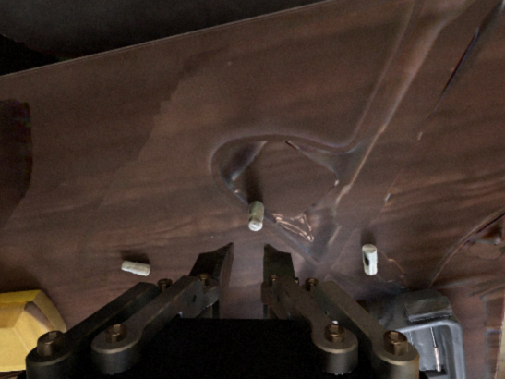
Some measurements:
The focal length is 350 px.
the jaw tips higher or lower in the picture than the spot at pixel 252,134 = lower
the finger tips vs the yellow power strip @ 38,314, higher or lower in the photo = higher
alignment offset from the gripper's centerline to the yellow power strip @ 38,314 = left: 16.3 centimetres and down: 7.5 centimetres
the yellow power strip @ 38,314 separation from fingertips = 19.0 centimetres
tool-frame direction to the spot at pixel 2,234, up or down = down
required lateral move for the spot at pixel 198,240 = left
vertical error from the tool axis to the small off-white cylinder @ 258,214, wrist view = up: 1.0 centimetres
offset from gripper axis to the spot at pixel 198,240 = left: 3.9 centimetres and down: 1.6 centimetres
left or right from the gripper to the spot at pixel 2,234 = left
